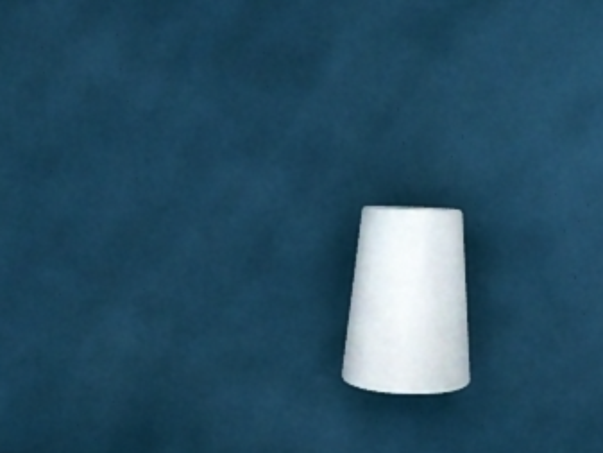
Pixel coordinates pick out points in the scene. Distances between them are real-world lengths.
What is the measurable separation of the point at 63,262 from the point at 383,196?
0.053 meters

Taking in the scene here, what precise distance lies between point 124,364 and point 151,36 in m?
0.054

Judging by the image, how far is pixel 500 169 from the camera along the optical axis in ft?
0.479

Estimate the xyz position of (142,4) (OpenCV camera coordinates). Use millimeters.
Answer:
(-24, -34, 148)

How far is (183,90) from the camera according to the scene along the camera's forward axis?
149 millimetres

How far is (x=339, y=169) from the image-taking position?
0.149 metres

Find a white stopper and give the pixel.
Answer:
[428, 314]

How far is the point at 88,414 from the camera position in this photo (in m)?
0.158

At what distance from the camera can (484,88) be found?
14.5cm

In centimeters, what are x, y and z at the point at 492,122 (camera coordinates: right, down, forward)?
(3.1, -1.7, 14.5)

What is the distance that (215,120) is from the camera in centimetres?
14.9

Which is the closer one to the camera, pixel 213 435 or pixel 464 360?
pixel 464 360

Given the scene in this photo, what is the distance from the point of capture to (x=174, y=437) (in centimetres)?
15.7

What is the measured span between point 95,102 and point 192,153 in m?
0.017

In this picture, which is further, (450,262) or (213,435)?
(213,435)

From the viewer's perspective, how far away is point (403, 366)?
132 millimetres
